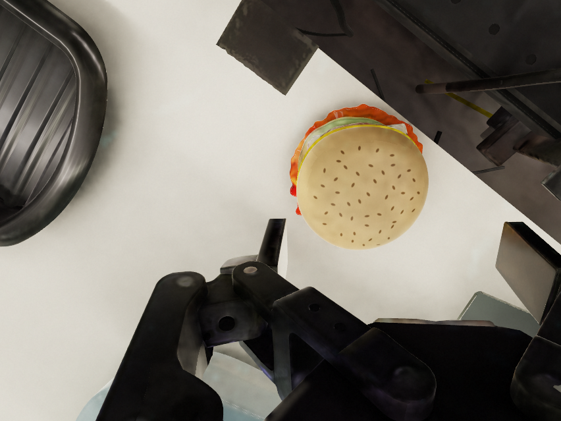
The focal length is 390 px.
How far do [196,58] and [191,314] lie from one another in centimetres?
18.0

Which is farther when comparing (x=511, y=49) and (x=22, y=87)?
(x=22, y=87)

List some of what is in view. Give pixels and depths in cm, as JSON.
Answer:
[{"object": "toy burger", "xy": [351, 181], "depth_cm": 18.7}]

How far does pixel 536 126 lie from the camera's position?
232mm

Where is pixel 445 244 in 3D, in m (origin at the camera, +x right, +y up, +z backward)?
(0.110, -0.023, -0.258)

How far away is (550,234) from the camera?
1.016 m

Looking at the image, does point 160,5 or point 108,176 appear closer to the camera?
point 160,5

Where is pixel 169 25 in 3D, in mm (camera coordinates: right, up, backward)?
(-65, 108, -234)

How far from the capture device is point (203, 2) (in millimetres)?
228

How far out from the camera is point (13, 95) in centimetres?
25.2

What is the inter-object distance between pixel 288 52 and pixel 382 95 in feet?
2.546

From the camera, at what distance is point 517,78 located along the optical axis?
19.6cm

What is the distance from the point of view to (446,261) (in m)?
0.261

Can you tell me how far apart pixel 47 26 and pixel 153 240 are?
138 mm

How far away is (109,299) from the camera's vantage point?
11.62 inches

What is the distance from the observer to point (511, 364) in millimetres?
83

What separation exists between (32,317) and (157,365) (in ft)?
0.918

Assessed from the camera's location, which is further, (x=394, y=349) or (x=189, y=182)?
(x=189, y=182)
